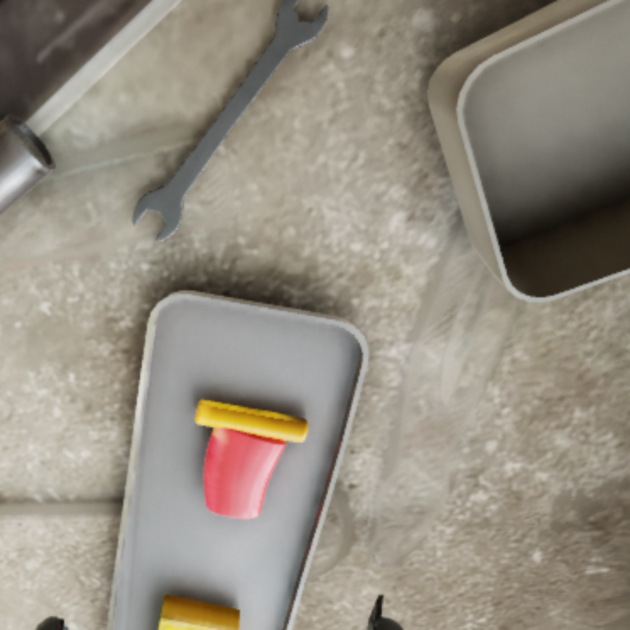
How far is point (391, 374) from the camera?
242 millimetres

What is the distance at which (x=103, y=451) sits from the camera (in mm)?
241

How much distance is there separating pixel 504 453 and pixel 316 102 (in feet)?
0.529

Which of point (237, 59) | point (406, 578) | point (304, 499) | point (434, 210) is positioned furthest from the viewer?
point (406, 578)

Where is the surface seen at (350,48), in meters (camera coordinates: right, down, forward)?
(0.009, -0.092, 0.204)

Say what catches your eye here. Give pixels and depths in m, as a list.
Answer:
- long grey-beige container (568, 157): 0.218 m

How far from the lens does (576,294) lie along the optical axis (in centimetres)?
24.0

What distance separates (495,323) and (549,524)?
96 millimetres

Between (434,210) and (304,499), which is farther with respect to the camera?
(304,499)

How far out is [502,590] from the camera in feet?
0.923

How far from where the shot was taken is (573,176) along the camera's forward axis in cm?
22.1

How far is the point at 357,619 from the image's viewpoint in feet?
0.917

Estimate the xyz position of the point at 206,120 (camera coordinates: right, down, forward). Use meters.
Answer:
(-0.041, -0.071, 0.205)

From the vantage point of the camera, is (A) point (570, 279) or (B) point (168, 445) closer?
(A) point (570, 279)

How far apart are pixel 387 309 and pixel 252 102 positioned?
0.308 ft

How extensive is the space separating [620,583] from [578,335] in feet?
0.403

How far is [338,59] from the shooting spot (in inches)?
8.04

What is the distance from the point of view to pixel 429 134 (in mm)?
216
